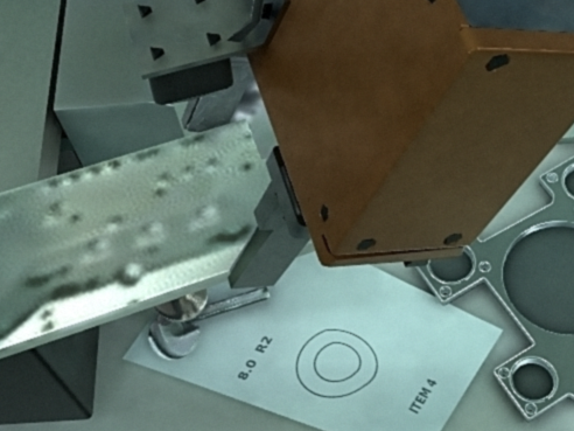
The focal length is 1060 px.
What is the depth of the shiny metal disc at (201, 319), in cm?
69.6
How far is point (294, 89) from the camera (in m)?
0.280
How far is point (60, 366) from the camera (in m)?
0.611
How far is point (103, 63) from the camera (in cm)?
51.7
